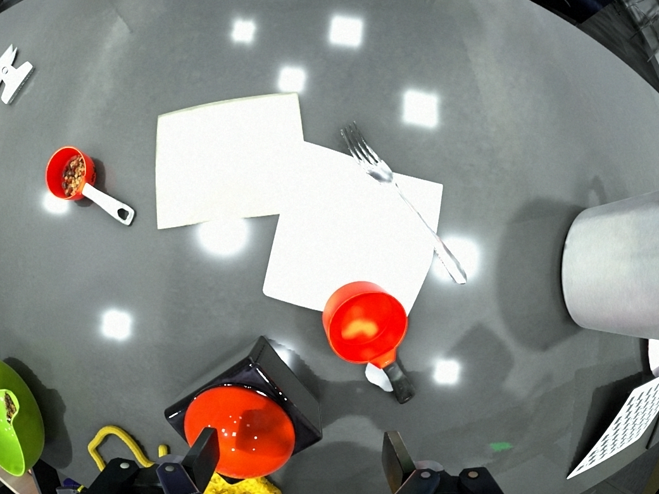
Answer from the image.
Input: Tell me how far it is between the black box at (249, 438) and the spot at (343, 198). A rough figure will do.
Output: 0.23 meters
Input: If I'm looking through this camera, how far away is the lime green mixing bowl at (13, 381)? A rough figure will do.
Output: 0.21 meters
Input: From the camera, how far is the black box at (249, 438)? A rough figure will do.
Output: 0.17 meters
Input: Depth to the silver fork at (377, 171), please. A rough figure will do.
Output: 0.30 meters
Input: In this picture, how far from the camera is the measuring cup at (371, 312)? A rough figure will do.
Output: 0.28 meters
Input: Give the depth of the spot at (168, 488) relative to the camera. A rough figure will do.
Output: 0.07 meters
